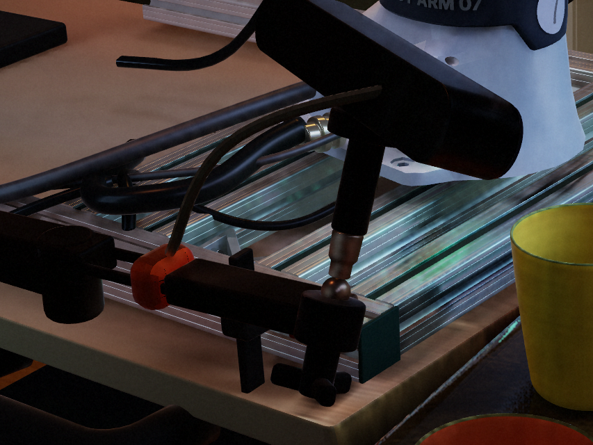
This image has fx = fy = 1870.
Would you say point (13, 186) lies more than 300 centimetres from where the camera is? (Y/N) -> N
Would you say point (420, 46) lies more than 80 centimetres from where the camera is? (Y/N) -> Y
Would you say point (348, 188) lies more than 41 centimetres from where the camera is? (Y/N) -> Y
Would you say point (292, 258) lies more than 80 centimetres from where the camera is? (Y/N) -> Y
Would you say point (363, 378) lies more than 200 centimetres from where the camera is? (Y/N) -> N
